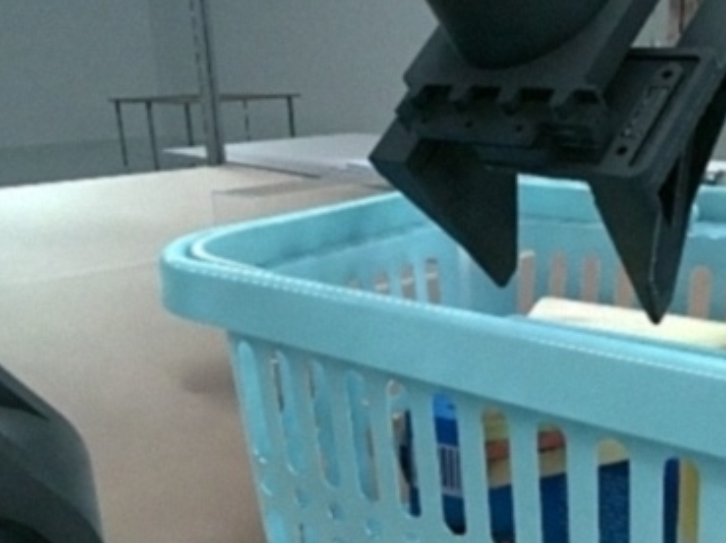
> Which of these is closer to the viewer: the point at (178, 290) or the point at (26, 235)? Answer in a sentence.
Between the point at (26, 235) and the point at (178, 290), the nearer to the camera turns out to be the point at (178, 290).
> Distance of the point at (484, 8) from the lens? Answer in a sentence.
The camera is separated from the point at (484, 8) by 26.2 cm.
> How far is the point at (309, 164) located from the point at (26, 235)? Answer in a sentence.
In the real scene, the point at (309, 164) and the point at (26, 235) are separated by 93.6 cm, point to point.
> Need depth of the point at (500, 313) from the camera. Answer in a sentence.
From the lens, the point at (500, 313) is about 47.7 cm away.
